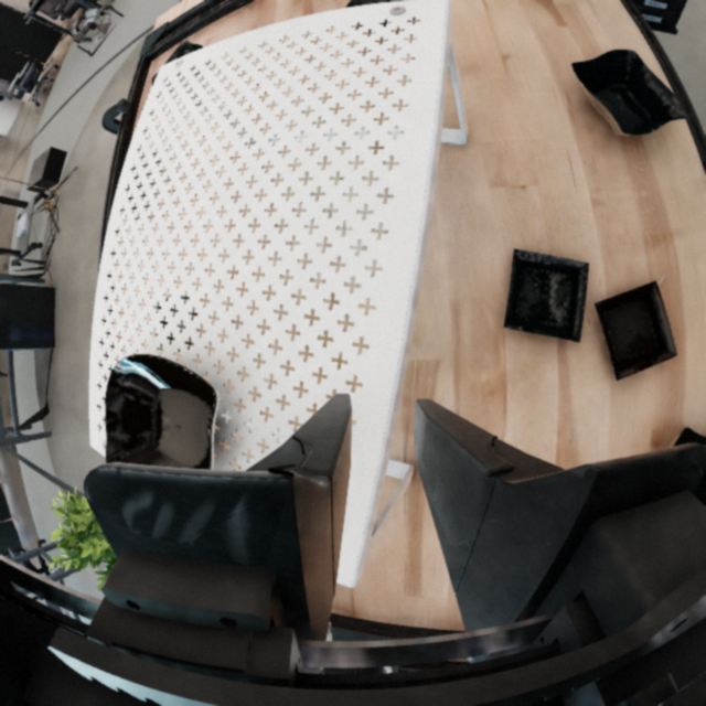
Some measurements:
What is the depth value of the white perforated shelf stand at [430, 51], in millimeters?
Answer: 129 mm
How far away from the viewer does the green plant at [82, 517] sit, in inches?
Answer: 11.6 in
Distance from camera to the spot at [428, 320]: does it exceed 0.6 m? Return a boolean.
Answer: false
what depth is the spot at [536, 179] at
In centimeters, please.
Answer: 25.0 cm
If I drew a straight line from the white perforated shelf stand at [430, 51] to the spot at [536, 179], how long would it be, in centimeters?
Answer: 16.9 cm
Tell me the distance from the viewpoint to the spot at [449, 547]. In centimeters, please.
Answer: 7.4 cm
